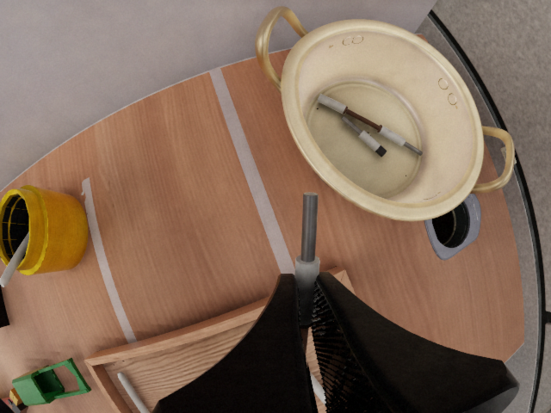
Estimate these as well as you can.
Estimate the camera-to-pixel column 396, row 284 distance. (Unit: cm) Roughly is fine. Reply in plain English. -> I'd estimate 20 cm.
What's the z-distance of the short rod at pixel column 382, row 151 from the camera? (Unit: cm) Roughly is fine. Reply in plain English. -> 20 cm.
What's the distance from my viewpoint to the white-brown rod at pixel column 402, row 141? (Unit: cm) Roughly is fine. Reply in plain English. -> Approximately 21 cm.
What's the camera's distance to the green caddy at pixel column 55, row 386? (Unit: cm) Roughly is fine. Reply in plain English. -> I'd say 17 cm.
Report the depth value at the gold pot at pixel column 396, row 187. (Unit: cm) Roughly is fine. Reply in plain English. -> Looks like 21 cm.
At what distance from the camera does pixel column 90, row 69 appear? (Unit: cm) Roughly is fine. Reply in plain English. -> About 15 cm from the camera.
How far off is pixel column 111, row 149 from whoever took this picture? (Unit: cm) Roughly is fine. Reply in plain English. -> 21 cm from the camera.
